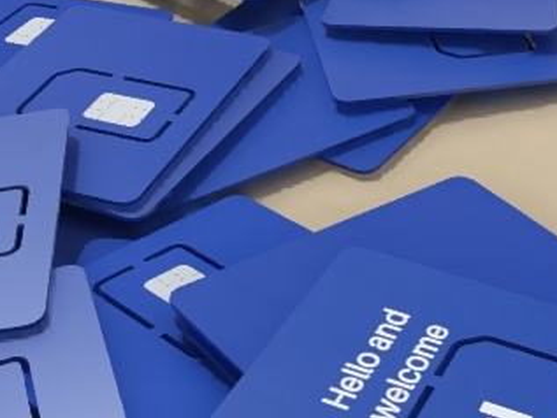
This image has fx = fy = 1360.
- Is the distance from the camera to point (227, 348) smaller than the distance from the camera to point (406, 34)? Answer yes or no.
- yes
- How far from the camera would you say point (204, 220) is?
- 216 millimeters
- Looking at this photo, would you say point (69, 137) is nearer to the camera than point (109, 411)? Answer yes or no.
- no
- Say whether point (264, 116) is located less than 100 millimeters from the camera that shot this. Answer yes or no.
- no
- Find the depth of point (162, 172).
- 222 millimeters
